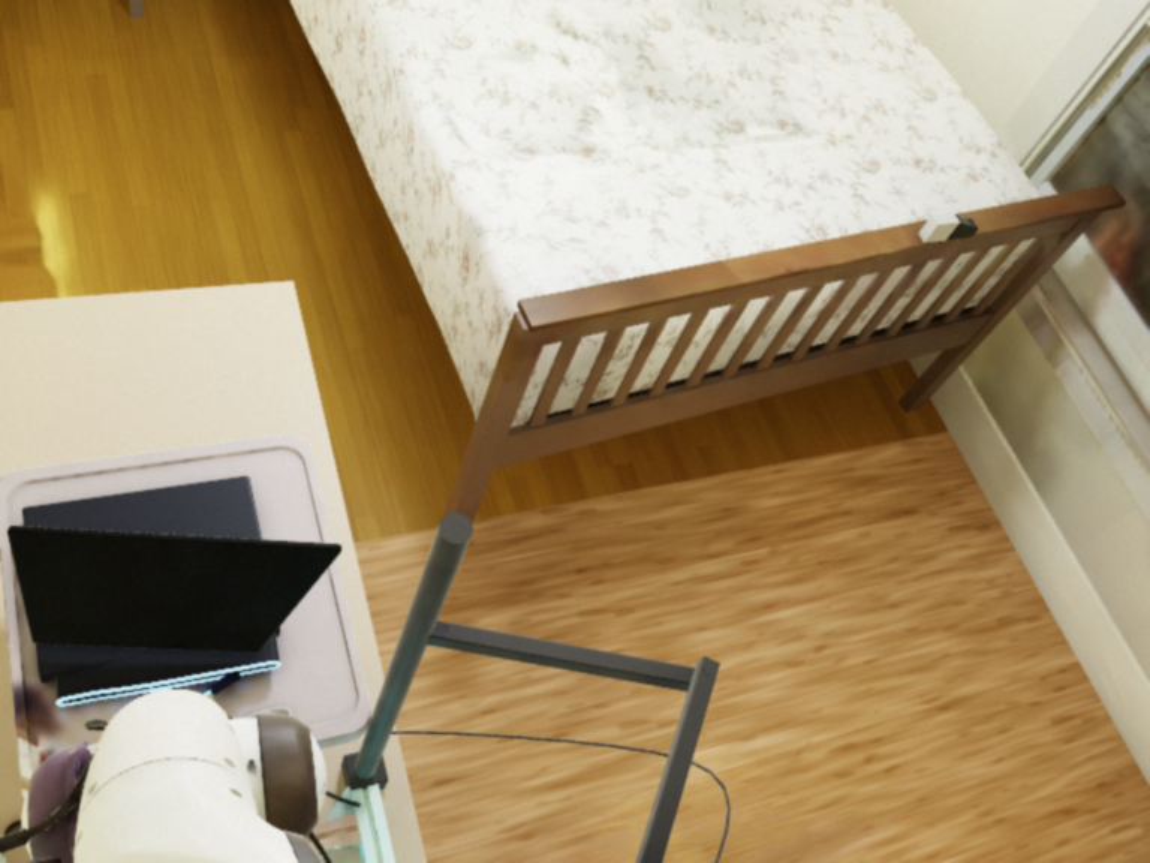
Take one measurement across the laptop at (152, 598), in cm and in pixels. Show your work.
Real size ≈ 33.0 cm
Opposite edges: (27, 616), (321, 574)
Apparent size = √((321 - 27)² + (616 - 574)²) = 297 px
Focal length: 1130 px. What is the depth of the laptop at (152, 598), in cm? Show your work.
Depth = focal length × real size / apparent size = 1130 × 33.0 / 297 = 125.6 cm
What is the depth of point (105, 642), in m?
1.31
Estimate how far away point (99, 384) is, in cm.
181.3
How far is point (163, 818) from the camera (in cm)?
67.3
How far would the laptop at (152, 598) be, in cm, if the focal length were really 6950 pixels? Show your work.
Depth = focal length × real size / apparent size = 6950 × 33.0 / 297 = 772.2 cm
